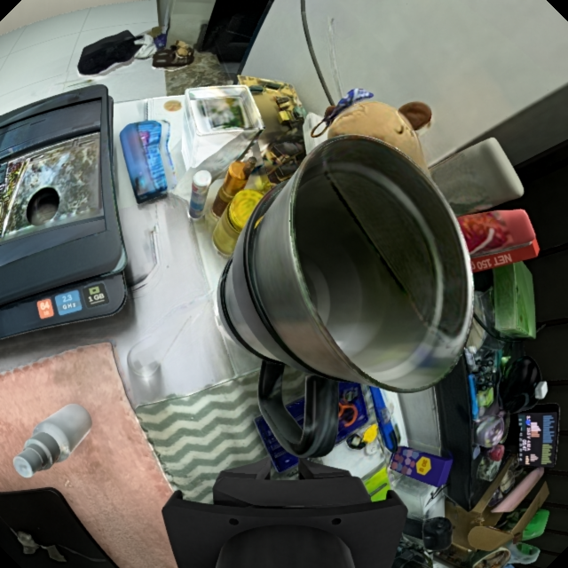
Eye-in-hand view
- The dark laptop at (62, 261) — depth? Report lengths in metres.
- 0.157 metres
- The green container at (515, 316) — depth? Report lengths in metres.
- 0.195 metres
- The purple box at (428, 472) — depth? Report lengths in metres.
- 0.239 metres
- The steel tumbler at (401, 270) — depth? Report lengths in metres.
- 0.146 metres
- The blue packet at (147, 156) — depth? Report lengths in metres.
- 0.231 metres
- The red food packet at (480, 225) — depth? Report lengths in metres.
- 0.140 metres
